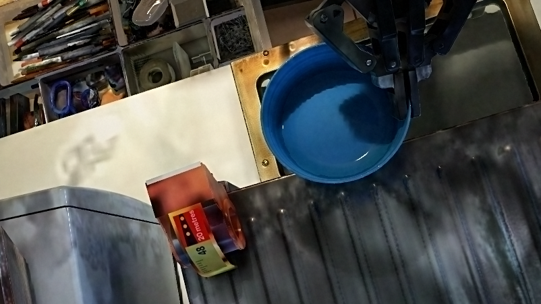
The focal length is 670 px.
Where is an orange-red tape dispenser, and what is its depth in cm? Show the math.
Position in the image: (168, 198)
Edge pixels: (179, 168), (217, 273)
Size in pixels = √((217 − 179)² + (273 − 168)²) = 112 px
Actual size ≈ 10.1 cm
Distance from the camera = focal length × actual size / size in pixels = 670 × 10.1 / 112 = 60.4 cm
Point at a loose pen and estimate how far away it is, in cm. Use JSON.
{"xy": [44, 31], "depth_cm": 118.4}
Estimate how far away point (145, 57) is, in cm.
116.2
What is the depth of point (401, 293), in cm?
57.9
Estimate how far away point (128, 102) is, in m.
0.94
